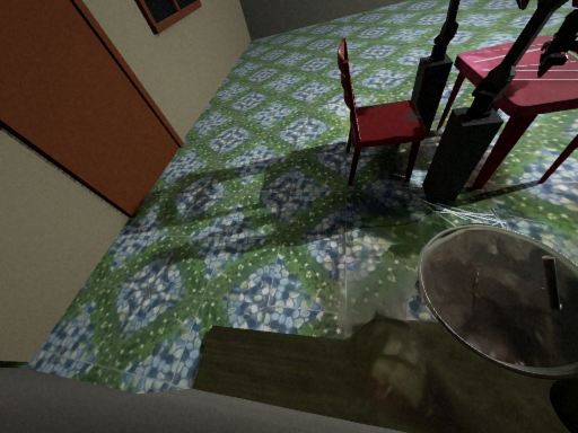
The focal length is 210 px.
<question>How much farther from the viewer is the red chair at 393,118 than the spot at 504,309? Use a full sentence.</question>
<answer>Relative to the camera, the red chair at 393,118 is deeper than the spot at 504,309 by 48.3 cm.</answer>
<question>How much farther from the viewer is the spot at 396,140 than the large round container at 492,280? Use a full sentence.</question>
<answer>Relative to the camera, the spot at 396,140 is deeper than the large round container at 492,280 by 32.2 cm.</answer>
<question>How much farther from the viewer is the spot at 522,131 than the spot at 502,64? Use a full sentence.</question>
<answer>Relative to the camera, the spot at 522,131 is deeper than the spot at 502,64 by 18.7 cm.</answer>
<question>Camera distance of the spot at 436,272? Use a full sentence.</question>
<answer>The camera's distance to the spot at 436,272 comes out to 89.6 cm.</answer>
<question>Find the real distance, not the image one, between the red chair at 393,118 and the large round container at 492,280. Use a full sentence.</question>
<answer>From the red chair at 393,118 to the large round container at 492,280 it is 95.0 cm.</answer>
